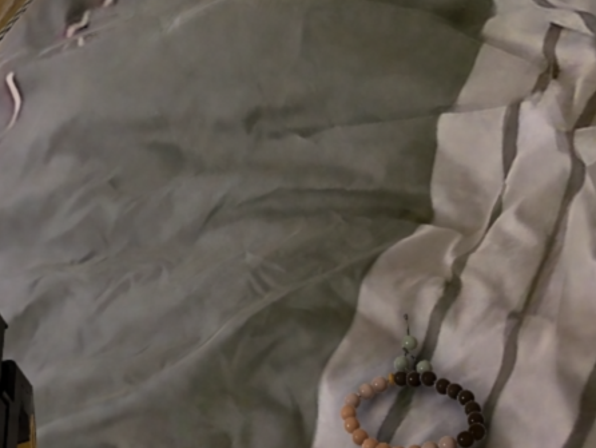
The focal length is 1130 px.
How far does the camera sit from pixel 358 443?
0.55m

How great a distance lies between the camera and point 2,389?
0.43 metres

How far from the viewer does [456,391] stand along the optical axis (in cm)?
54.4

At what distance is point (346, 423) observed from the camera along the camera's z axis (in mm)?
556

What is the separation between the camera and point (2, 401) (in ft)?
1.40
